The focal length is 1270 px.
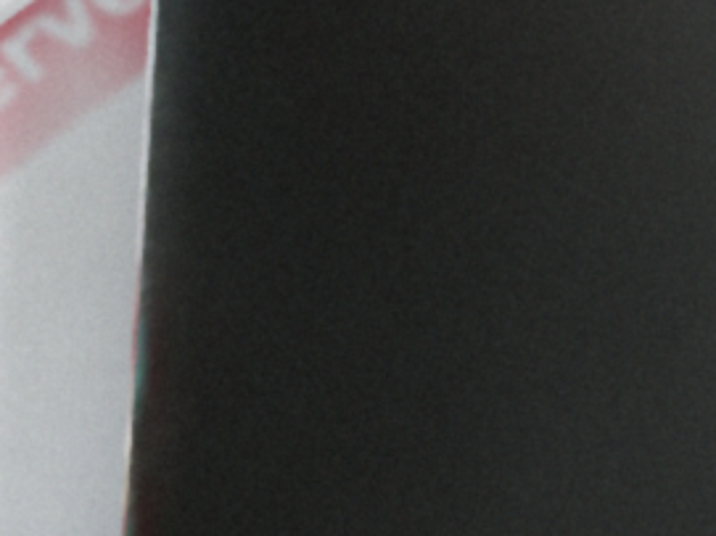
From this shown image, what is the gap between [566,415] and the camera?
0.416 ft

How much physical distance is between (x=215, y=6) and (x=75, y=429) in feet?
0.18

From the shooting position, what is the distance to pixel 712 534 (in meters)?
0.12

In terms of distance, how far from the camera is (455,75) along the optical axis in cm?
13.2

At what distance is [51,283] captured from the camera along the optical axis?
0.16 metres

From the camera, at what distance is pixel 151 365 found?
12.8cm

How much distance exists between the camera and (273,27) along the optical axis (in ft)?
0.44

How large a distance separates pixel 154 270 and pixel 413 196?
0.03 metres

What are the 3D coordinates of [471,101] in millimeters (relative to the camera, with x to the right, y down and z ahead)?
(12, -17, 132)

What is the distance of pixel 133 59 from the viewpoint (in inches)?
6.40

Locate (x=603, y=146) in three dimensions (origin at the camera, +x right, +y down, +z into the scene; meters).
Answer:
(0.026, -0.013, 0.131)

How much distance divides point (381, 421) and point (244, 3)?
45 mm

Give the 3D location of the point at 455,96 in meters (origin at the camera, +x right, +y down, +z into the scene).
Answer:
(0.010, -0.018, 0.132)

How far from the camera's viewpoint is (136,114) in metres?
0.16

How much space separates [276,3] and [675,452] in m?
0.06

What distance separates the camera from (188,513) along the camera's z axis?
0.13 metres
